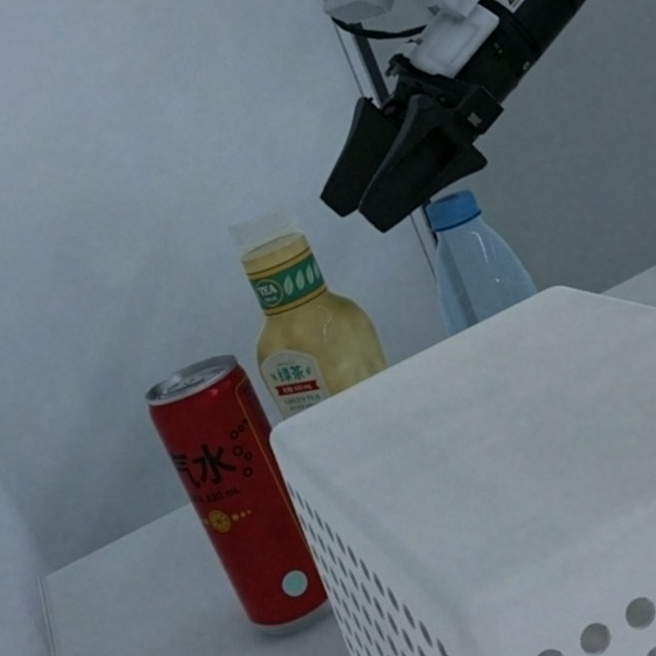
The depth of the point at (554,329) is 50.5 centimeters.
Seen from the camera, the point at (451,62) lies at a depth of 71.0 centimeters.
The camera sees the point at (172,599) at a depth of 77.6 centimeters.
